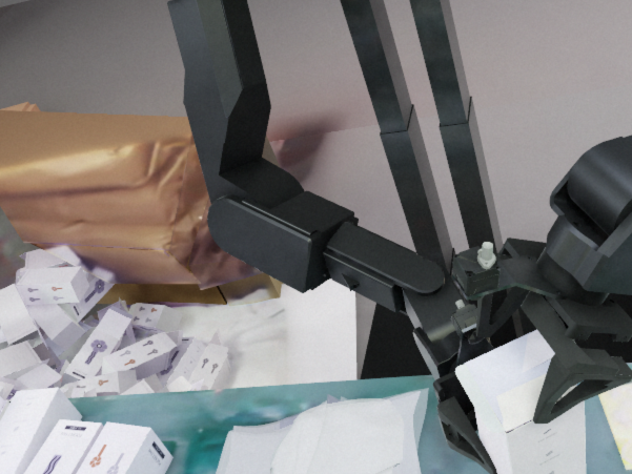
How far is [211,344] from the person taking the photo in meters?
2.106

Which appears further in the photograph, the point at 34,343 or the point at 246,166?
the point at 34,343

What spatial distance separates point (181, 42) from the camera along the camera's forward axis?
89.3 cm

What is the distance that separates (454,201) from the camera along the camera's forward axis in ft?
7.787

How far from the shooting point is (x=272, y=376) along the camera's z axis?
2.050m

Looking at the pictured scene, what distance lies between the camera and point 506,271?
51.5 cm

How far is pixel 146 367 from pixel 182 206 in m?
0.457

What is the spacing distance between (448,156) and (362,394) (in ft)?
1.277

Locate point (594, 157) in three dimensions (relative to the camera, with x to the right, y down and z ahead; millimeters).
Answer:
(198, -57, 500)

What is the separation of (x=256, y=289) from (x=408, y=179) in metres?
1.171

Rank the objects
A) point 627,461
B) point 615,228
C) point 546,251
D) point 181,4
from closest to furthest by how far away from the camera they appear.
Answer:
1. point 615,228
2. point 546,251
3. point 627,461
4. point 181,4

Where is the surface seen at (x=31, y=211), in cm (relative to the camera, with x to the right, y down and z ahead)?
(-86.7, -8.0, 227.7)

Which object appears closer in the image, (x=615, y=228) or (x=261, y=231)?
(x=615, y=228)

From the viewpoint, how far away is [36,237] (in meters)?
2.156

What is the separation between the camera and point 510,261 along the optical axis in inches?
20.86

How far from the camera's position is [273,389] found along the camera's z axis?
1032 mm

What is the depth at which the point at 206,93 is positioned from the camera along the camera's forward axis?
2.948 ft

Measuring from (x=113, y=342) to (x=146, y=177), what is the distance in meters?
0.504

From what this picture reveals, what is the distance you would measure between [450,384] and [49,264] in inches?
68.47

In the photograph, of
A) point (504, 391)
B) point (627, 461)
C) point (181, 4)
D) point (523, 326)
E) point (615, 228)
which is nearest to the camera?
point (615, 228)

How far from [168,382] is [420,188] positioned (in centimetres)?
116.7

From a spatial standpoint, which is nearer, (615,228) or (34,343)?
(615,228)

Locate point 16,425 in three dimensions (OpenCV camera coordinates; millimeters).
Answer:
(-408, 256, 1038)
